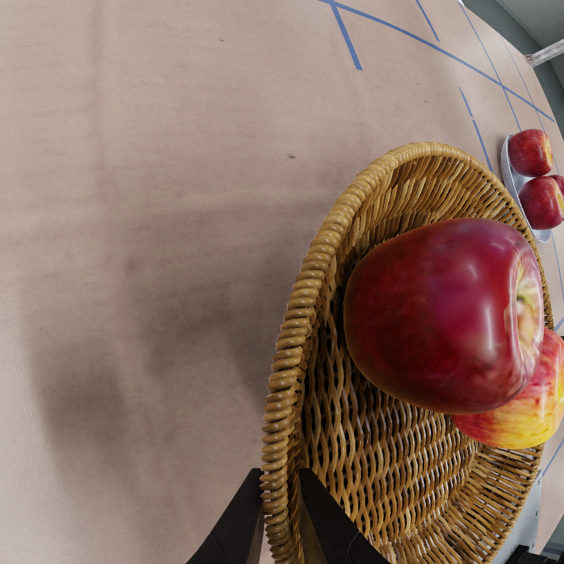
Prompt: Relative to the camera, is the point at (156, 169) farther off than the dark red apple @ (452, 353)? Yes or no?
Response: Yes.

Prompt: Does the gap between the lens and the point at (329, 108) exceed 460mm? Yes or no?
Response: No.

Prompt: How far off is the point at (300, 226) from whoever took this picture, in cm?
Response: 25.6cm.

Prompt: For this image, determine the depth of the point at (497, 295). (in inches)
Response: 3.6in.

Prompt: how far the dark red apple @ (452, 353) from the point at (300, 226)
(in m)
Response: 0.173m.

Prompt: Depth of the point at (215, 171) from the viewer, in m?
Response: 0.227m.

